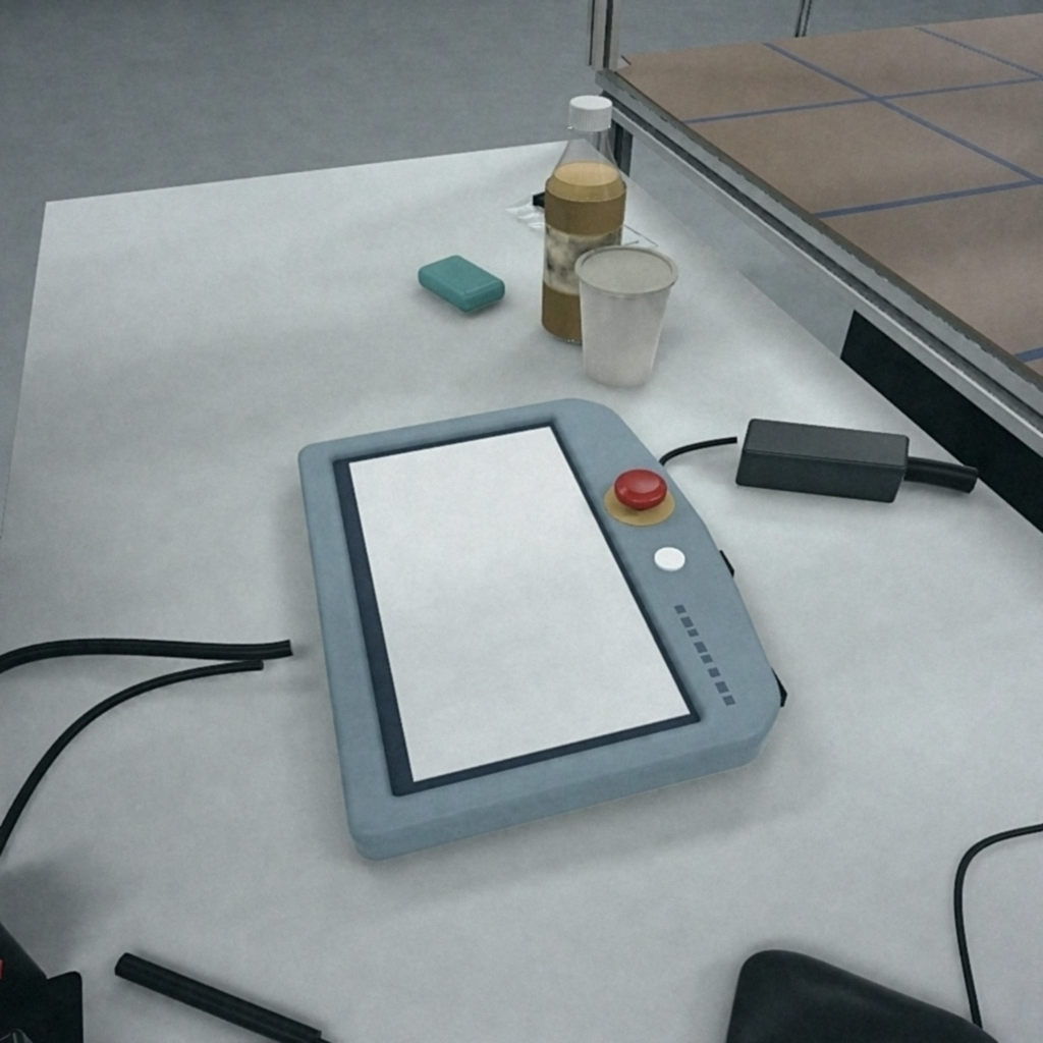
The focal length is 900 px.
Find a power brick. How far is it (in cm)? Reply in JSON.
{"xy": [819, 449], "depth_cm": 60.3}
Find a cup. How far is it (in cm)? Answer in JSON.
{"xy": [614, 318], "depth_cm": 66.6}
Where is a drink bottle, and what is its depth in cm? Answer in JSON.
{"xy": [594, 184], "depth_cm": 67.3}
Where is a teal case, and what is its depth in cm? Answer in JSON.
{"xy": [457, 271], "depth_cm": 81.3}
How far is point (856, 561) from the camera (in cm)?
57.1
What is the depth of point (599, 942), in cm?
39.3
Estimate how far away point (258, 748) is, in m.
0.465
